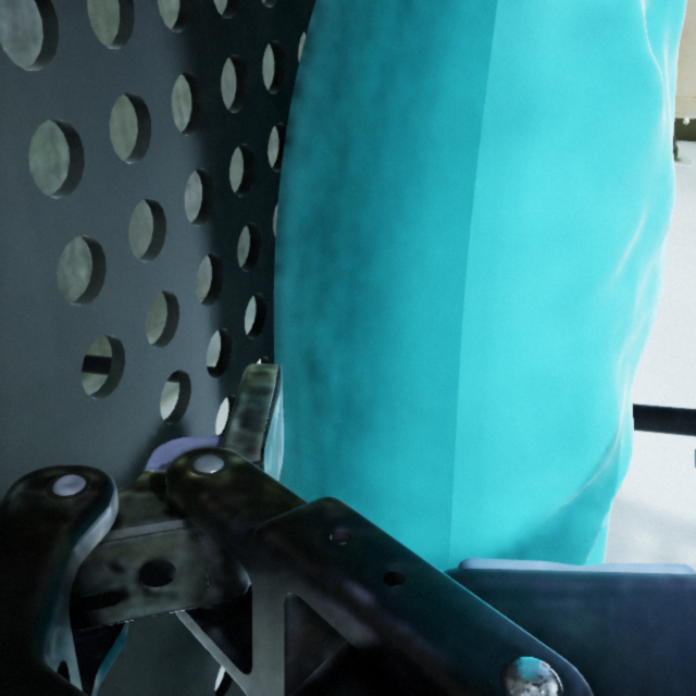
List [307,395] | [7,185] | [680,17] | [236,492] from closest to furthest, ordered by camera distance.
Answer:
[236,492], [7,185], [680,17], [307,395]

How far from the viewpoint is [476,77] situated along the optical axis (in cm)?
11.6

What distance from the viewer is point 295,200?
168 millimetres

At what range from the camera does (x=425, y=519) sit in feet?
0.532

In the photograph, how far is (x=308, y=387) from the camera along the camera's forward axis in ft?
0.580

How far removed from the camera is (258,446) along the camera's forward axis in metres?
0.120

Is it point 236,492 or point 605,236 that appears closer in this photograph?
point 236,492

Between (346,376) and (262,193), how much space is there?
75 mm

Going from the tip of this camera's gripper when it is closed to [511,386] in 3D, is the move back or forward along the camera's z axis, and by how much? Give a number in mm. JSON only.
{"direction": "back", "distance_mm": 26}

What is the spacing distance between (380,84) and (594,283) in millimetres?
52

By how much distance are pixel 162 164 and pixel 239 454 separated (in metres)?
0.076

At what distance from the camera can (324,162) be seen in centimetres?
14.9

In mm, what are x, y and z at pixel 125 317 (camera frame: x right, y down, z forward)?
(-47, -7, 162)

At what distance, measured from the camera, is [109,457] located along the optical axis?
166 millimetres

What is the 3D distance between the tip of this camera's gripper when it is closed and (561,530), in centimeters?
3.6

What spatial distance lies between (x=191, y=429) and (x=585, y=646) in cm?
13.3

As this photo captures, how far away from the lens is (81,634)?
0.356 feet

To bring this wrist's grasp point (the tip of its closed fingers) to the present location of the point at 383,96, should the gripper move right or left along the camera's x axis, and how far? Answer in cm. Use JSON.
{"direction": "left", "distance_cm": 2.4}

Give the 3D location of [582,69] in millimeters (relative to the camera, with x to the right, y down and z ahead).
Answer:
(36, -43, 117)

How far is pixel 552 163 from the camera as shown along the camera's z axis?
124 mm

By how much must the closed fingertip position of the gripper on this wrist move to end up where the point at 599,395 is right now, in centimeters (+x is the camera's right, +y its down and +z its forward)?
(2.1, 0.2, -1.3)

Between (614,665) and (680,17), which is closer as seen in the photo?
(614,665)

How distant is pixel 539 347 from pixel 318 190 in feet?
0.175

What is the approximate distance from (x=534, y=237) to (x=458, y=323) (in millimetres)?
20

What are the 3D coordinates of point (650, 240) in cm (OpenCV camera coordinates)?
(6.3, -2.2, 15.8)

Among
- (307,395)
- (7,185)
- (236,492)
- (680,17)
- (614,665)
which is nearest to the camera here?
(614,665)
